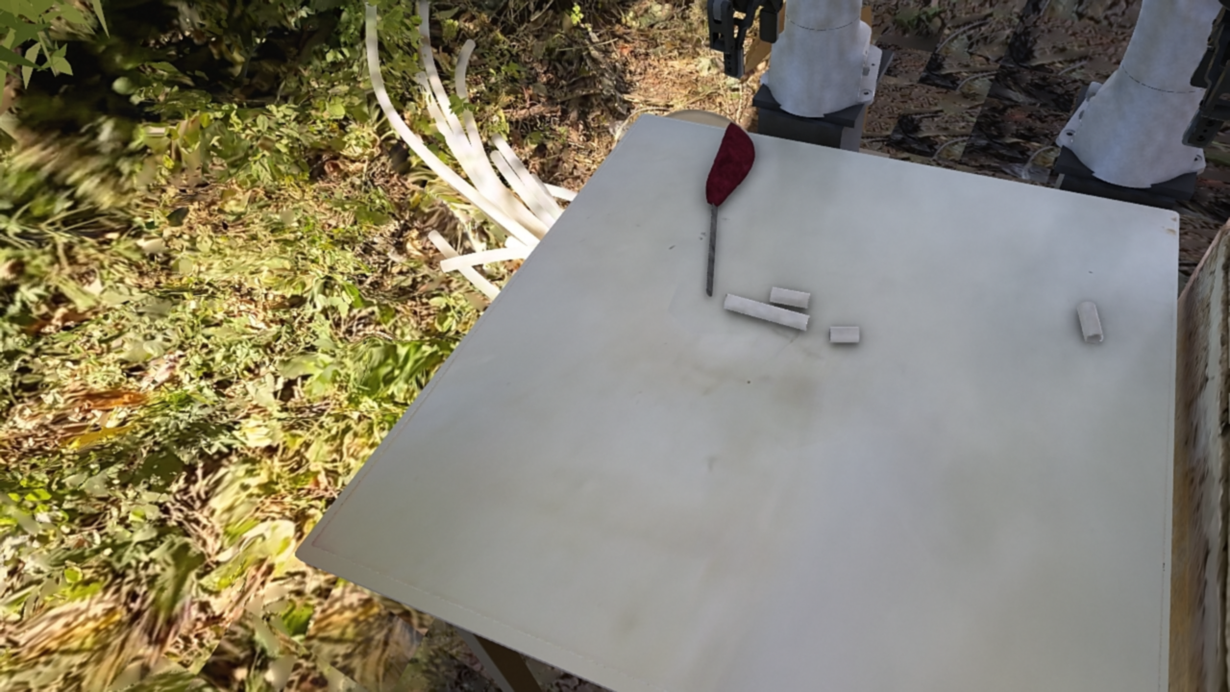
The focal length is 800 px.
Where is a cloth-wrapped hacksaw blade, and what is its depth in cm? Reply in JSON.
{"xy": [728, 162], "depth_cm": 119.7}
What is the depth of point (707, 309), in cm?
105.5
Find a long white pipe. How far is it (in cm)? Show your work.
Location: (799, 318)
Endpoints: (724, 300), (808, 323)
Size in pixels = √((808 − 724)² + (323 − 300)²) = 87 px
Physical size ≈ 11.1 cm
Depth = focal length × physical size ÷ size in pixels = 800 × 11.1 ÷ 87 = 102.1 cm
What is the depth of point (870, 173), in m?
1.184
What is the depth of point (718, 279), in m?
1.086
